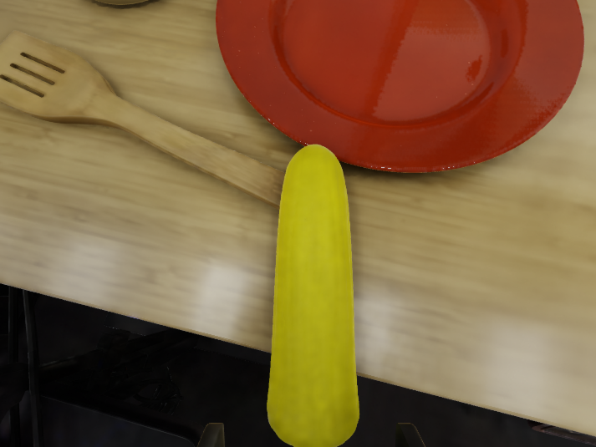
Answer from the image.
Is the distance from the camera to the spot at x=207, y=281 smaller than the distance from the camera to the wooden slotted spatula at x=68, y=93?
Yep

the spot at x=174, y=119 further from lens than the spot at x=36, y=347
Nope

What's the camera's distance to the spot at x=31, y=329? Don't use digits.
Two hundred eighteen millimetres

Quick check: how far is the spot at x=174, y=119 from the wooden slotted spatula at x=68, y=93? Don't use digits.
Seventy-eight millimetres

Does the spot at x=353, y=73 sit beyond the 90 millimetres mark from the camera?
Yep

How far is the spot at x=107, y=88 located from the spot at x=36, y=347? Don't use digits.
Two hundred thirty-one millimetres

